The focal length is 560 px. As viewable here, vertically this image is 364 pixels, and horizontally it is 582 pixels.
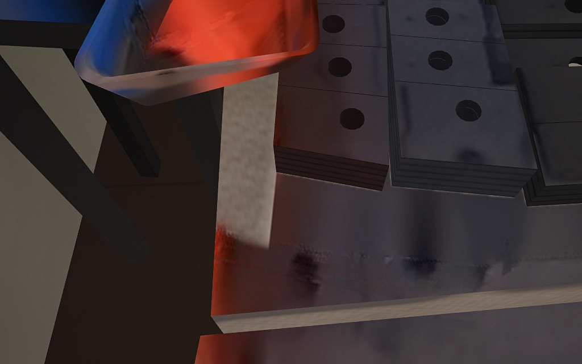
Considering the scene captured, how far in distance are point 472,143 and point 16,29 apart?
40.7cm

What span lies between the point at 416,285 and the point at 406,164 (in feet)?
0.286

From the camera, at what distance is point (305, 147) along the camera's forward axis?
1.319 feet

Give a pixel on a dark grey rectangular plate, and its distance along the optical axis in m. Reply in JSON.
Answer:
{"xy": [400, 17], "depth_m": 0.446}

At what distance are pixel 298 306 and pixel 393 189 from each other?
0.117 m

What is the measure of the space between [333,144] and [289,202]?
0.061 metres

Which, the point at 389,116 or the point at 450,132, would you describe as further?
the point at 389,116

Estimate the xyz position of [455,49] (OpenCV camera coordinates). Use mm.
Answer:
(127, -102, 431)

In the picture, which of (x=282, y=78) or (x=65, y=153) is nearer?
(x=282, y=78)

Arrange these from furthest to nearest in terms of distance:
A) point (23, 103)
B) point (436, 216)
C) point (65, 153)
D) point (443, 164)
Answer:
point (65, 153), point (23, 103), point (436, 216), point (443, 164)

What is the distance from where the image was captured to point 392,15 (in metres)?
0.447

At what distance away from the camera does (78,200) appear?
34.99 inches

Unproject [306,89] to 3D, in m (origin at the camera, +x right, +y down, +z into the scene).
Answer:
(0.012, -0.070, 0.424)

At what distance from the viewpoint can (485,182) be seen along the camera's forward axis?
41.3cm

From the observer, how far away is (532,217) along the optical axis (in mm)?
421

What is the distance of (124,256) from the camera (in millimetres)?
1152

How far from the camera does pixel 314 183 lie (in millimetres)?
438

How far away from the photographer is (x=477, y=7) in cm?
44.8
